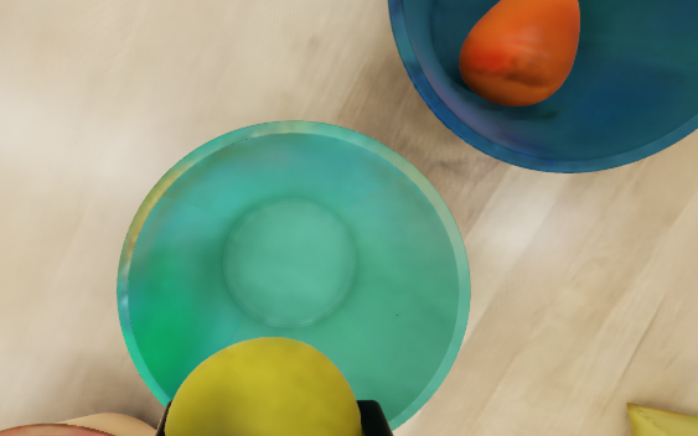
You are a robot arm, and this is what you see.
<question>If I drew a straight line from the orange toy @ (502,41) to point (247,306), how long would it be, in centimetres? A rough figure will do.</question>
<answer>roughly 15 centimetres</answer>
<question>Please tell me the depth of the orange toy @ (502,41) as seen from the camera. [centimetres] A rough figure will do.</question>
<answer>Roughly 16 centimetres from the viewpoint.</answer>
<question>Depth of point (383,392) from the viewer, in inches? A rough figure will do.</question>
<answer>7 inches, roughly.</answer>
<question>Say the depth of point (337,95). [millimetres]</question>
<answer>I'd say 199 millimetres.</answer>
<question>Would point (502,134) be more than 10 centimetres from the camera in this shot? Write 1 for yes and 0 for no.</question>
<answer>1</answer>
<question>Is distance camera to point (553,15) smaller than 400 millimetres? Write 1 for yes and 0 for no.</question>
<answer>1</answer>
